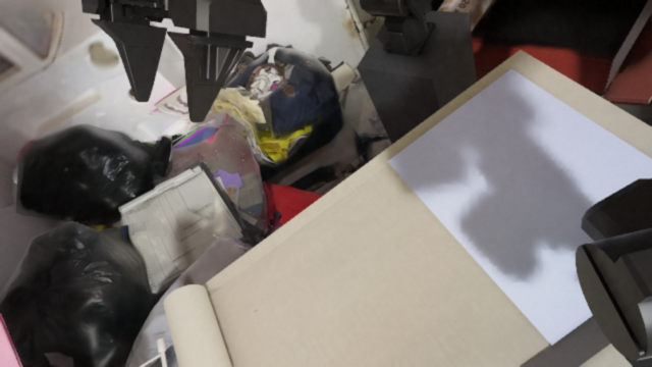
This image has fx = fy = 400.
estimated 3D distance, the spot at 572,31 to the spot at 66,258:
108.1 cm.
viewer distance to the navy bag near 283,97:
120.8 cm.
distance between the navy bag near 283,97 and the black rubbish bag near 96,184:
59.2 cm.
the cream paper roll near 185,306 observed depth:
51.0 cm.
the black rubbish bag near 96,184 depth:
112.0 cm.
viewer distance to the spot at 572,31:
76.8 cm.
